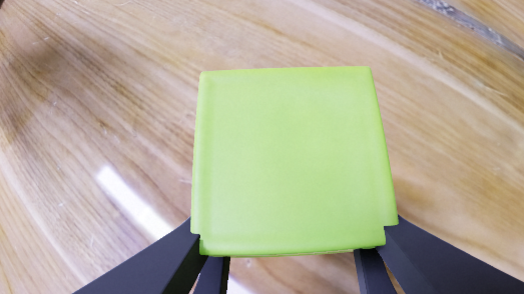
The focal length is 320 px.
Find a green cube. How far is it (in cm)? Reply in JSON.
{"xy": [257, 190], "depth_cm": 8.0}
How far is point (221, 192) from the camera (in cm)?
8.0
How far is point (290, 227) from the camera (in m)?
0.076
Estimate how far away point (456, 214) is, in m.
0.191
